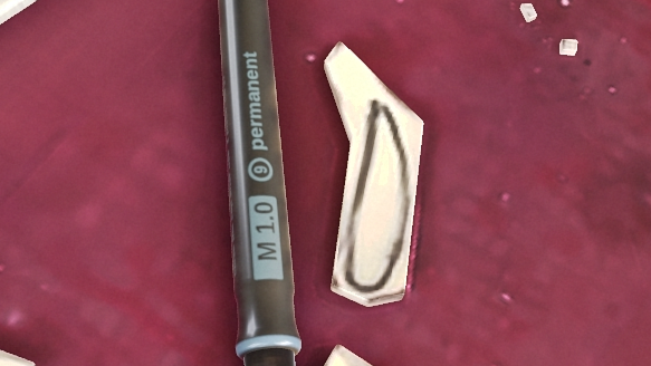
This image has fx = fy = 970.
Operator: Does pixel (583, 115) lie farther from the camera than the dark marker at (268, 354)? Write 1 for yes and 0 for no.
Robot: 1
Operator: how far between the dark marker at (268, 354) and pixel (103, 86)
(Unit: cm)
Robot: 9.3 centimeters
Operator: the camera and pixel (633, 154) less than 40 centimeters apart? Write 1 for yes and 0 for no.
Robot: 1
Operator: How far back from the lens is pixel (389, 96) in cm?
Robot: 26.9 centimeters
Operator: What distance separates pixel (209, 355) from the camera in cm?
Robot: 23.8 centimeters
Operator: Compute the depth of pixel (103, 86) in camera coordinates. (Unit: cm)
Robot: 26.9 centimeters
